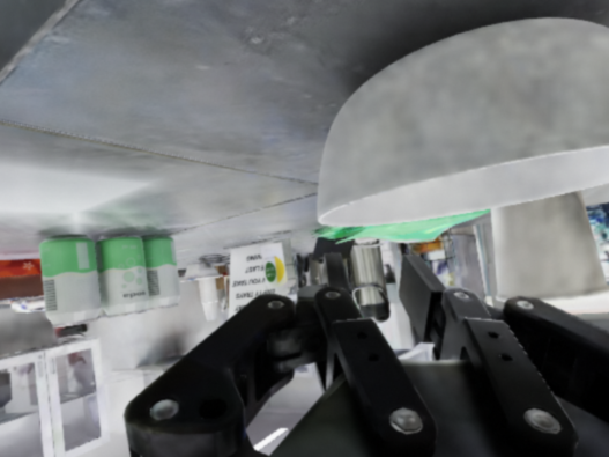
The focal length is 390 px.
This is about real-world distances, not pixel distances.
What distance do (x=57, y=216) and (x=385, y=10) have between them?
1.320ft

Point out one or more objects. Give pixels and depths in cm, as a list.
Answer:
- white bowl (556, 126): 12.5 cm
- green white can (62, 284): 50.9 cm

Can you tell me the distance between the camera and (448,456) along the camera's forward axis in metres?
0.07

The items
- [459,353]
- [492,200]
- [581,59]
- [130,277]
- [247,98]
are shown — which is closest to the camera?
[459,353]

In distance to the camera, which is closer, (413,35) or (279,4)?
(279,4)

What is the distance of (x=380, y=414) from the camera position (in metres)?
0.07

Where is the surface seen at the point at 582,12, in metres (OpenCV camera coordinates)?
(0.121, -0.093, 0.171)

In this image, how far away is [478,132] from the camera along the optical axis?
5.17 inches

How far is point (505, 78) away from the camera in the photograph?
0.13 metres

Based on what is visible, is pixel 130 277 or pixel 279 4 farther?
pixel 130 277

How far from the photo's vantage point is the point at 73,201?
365mm

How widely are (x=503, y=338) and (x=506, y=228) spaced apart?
28.7 centimetres

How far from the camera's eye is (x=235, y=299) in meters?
1.06

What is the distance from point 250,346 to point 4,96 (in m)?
0.16

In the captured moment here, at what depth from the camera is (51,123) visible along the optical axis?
0.20 metres

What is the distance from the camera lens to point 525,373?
0.08m

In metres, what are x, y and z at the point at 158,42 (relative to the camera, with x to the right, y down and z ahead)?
(-0.055, -0.070, 0.151)

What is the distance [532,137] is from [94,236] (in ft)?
1.95
